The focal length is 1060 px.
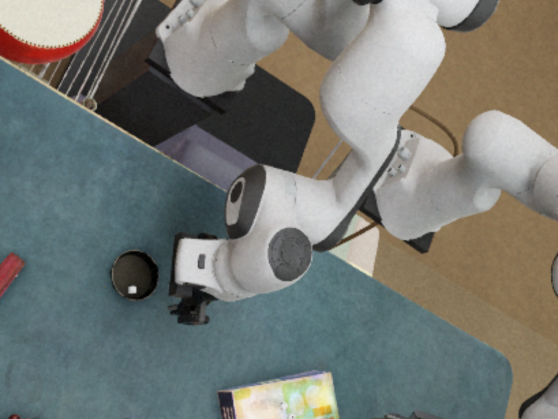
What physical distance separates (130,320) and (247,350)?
0.22m

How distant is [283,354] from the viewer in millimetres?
1866

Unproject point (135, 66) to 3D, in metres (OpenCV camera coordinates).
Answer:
(-0.262, -0.262, 1.935)

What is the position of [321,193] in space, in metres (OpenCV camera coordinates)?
(0.060, -0.023, 1.492)

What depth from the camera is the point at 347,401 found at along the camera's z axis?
191.9cm

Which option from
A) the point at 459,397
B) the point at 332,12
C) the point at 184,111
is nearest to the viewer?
the point at 332,12

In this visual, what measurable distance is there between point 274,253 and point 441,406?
30.80 inches

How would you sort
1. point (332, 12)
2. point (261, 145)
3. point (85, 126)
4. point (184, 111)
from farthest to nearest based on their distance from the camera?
1. point (261, 145)
2. point (184, 111)
3. point (85, 126)
4. point (332, 12)

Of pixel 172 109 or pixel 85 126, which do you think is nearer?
pixel 85 126

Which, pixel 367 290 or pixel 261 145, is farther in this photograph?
pixel 261 145

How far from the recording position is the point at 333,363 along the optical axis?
1919 millimetres

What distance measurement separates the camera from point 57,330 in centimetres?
165.7

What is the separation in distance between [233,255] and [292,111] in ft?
4.15

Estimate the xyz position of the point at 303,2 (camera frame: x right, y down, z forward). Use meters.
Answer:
(0.036, -0.307, 1.555)

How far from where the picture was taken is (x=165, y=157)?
5.960 ft

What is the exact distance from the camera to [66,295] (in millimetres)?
1675

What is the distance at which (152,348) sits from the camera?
1735mm

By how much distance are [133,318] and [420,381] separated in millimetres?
604

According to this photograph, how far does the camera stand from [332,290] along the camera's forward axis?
1.95 metres

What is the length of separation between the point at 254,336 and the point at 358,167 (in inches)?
20.19

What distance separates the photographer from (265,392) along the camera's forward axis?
5.822 ft

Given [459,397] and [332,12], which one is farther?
[459,397]

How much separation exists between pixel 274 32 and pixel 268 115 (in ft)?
3.12
